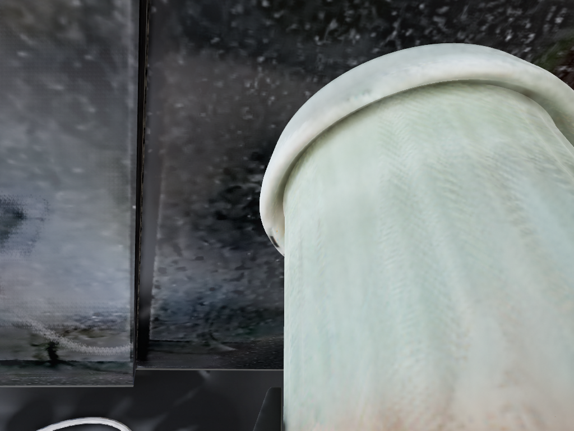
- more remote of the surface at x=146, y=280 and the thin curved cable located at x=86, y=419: The thin curved cable located at x=86, y=419.
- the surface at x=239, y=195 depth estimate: 27.7 centimeters.
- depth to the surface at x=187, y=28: 18.7 centimeters.
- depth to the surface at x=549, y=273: 6.8 centimeters.
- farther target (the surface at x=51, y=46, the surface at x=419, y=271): The surface at x=51, y=46.
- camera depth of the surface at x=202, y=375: 52.7 centimeters.
